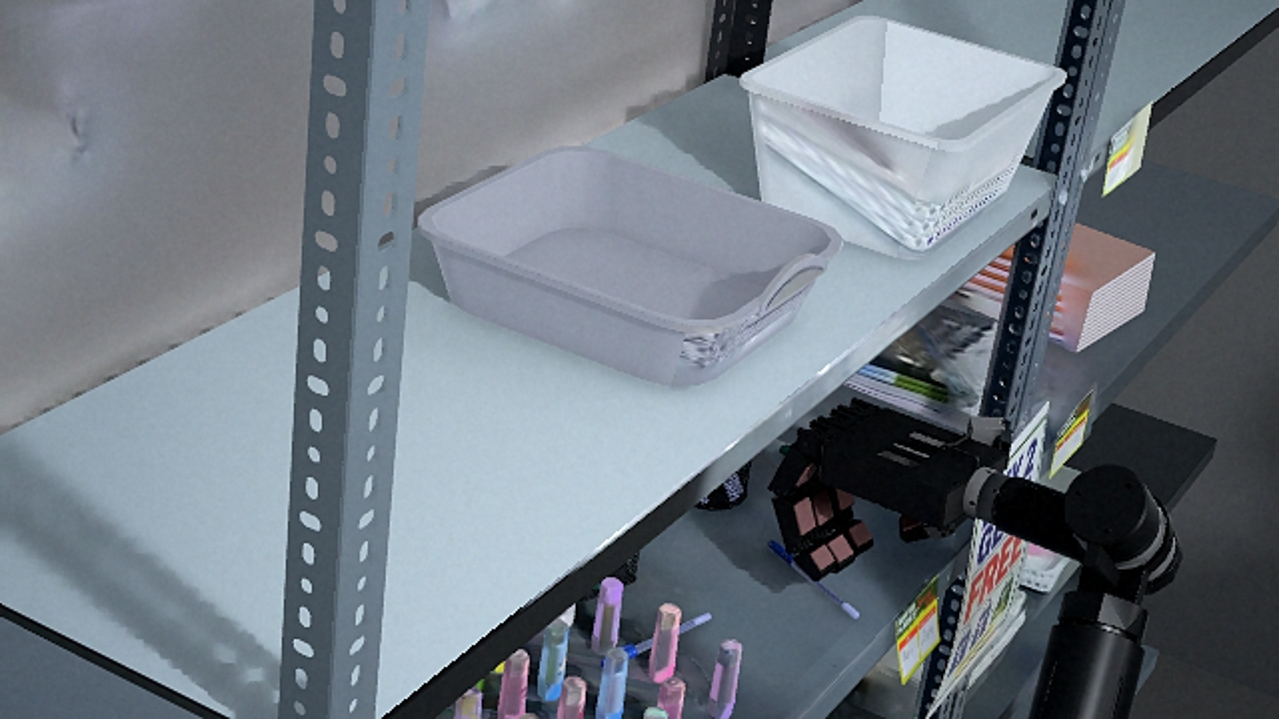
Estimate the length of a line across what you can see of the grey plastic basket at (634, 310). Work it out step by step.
Physical span ≈ 29.4 cm
Opposite edges: (437, 202), (793, 320)
Span in pixels = √((793 − 437)² + (320 − 202)²) = 375 px
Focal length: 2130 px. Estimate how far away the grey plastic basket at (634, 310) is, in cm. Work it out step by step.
Distance = focal length × physical span ÷ span in pixels = 2130 × 29.4 ÷ 375 = 167.0 cm
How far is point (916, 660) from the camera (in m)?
2.085
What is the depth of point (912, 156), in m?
1.780
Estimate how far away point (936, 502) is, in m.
1.842
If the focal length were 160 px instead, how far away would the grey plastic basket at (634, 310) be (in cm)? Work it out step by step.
Distance = focal length × physical span ÷ span in pixels = 160 × 29.4 ÷ 375 = 12.5 cm
